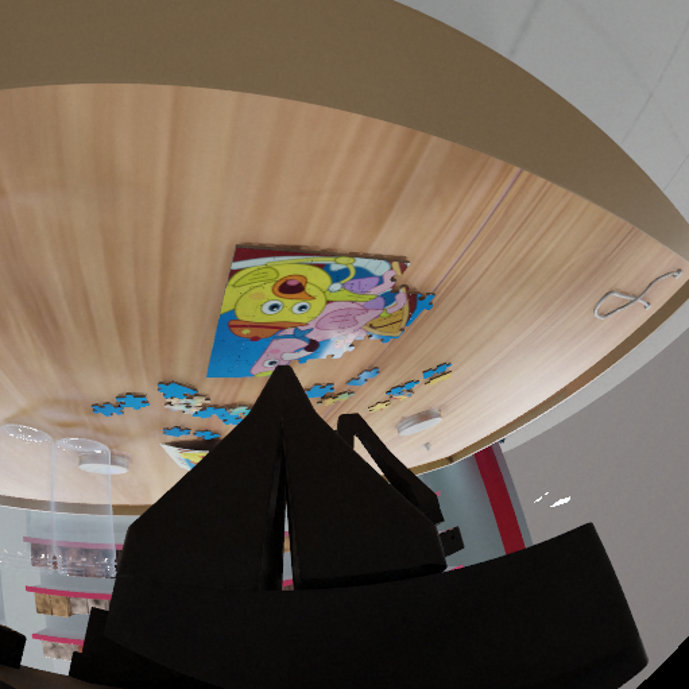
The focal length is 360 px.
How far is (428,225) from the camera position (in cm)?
13.8

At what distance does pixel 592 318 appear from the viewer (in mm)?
334

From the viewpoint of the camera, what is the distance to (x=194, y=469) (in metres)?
0.055

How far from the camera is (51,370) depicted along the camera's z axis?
150 millimetres

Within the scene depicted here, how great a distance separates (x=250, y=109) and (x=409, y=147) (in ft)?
0.173

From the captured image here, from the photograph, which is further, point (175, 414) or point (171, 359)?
point (175, 414)

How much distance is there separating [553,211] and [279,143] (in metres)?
0.141

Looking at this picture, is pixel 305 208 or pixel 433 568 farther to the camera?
pixel 305 208

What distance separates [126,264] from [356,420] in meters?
0.164

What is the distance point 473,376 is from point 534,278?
0.156 metres

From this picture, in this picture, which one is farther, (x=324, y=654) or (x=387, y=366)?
(x=387, y=366)

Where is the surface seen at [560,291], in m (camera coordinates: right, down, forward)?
(0.166, -0.034, 0.240)

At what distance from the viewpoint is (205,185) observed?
0.094 m

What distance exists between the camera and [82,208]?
0.084 metres

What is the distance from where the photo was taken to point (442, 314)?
209 mm

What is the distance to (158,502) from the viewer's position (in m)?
0.045

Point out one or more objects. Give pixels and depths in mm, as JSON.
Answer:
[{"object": "partly built cartoon jigsaw puzzle", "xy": [356, 320], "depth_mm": 181}, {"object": "clear plastic jar", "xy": [23, 449], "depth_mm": 189}]

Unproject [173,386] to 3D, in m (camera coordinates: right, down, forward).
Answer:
(-0.098, 0.027, 0.191)
